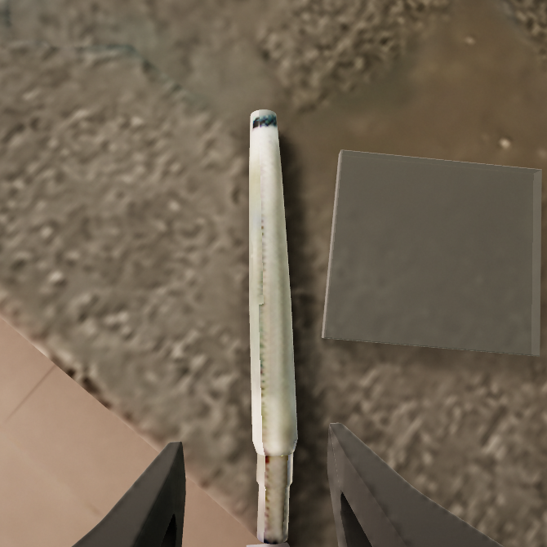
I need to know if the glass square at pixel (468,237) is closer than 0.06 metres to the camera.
No.
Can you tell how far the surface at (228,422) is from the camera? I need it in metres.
0.141 metres.
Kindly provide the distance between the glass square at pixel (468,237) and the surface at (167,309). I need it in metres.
0.098 metres.
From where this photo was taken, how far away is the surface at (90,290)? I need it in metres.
0.143 metres.
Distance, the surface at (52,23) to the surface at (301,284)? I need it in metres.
0.123 metres.
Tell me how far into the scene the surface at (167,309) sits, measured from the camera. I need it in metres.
0.143 metres.
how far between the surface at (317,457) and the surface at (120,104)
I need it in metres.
0.130 metres.
